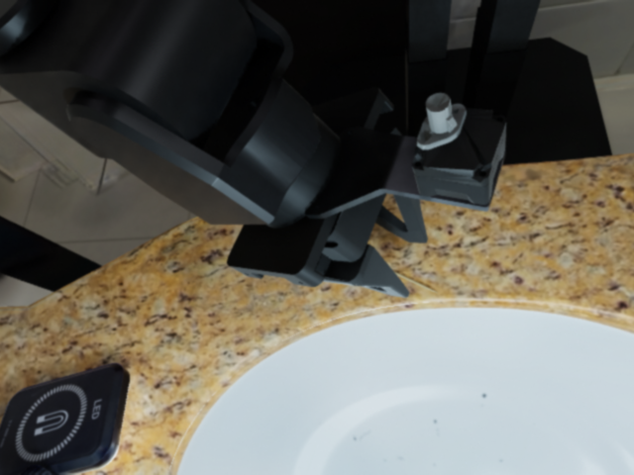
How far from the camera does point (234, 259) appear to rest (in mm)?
231

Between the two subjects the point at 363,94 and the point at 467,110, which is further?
the point at 363,94

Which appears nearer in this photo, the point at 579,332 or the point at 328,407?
the point at 579,332

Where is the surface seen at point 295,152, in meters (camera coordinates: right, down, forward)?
(-0.009, -0.034, 0.181)

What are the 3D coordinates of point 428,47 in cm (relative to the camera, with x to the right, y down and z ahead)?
(13.7, -23.4, 55.4)

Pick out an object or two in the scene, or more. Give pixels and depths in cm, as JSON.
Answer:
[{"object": "black magnetic charger", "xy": [71, 414], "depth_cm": 29.6}]

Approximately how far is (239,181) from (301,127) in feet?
0.113

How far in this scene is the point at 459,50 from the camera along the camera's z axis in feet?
3.268

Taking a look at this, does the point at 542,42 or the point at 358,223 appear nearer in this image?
the point at 358,223

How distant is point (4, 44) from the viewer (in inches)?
6.73

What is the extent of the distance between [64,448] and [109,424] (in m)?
0.029

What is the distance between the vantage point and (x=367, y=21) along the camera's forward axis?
100.2cm

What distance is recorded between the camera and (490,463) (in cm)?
39.9

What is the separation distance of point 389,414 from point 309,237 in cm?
27.7

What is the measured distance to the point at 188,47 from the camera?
0.513 feet

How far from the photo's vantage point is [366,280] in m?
0.212

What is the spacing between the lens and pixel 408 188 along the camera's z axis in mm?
169

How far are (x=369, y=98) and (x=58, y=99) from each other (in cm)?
13.4
